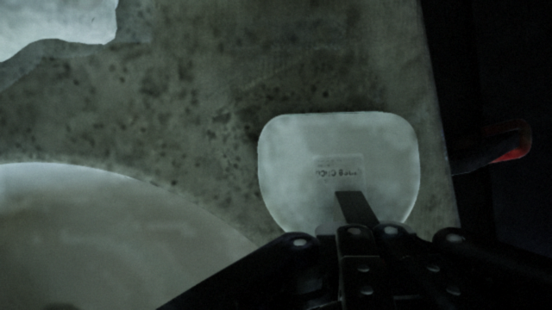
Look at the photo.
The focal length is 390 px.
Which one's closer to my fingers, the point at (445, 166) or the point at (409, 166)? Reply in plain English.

The point at (409, 166) is the nearer one.

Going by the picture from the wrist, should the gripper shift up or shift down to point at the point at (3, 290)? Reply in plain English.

Move down in the image.

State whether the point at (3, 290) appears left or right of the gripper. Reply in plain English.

Easy: left.

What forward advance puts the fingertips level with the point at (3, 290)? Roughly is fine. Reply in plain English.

7 inches in the pointing direction.

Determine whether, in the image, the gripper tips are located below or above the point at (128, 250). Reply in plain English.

In the image, the gripper tips are above the point at (128, 250).

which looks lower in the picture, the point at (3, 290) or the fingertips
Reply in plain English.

In the picture, the point at (3, 290) appears lower than the fingertips.

